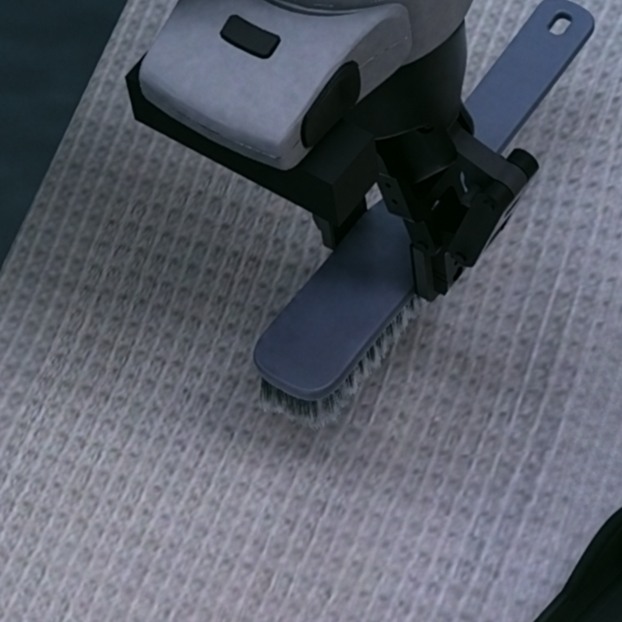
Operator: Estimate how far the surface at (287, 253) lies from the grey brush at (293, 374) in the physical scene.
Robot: around 0.12 m
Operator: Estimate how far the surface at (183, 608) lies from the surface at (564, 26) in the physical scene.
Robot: around 0.32 m
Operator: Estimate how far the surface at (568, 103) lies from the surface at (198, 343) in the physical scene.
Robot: around 0.19 m
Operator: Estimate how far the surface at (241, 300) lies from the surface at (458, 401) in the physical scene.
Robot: around 0.10 m
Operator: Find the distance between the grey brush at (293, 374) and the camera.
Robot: around 1.30 m
